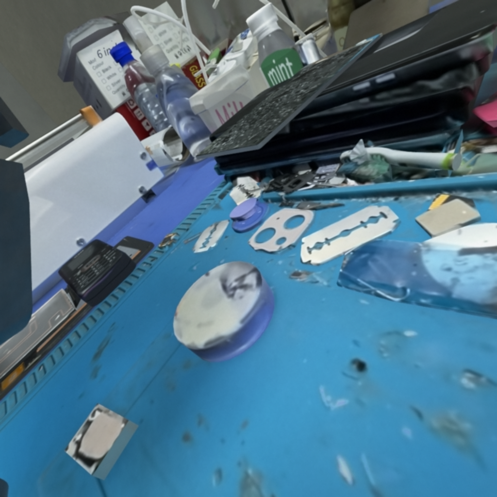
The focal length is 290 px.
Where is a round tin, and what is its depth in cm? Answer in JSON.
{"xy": [228, 311], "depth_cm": 11.8}
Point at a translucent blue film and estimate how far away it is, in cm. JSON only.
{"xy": [390, 271], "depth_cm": 10.8}
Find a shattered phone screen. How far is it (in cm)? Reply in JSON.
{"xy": [314, 77], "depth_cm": 20.5}
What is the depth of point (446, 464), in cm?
6.5
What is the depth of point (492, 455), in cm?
6.2
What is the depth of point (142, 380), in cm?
13.6
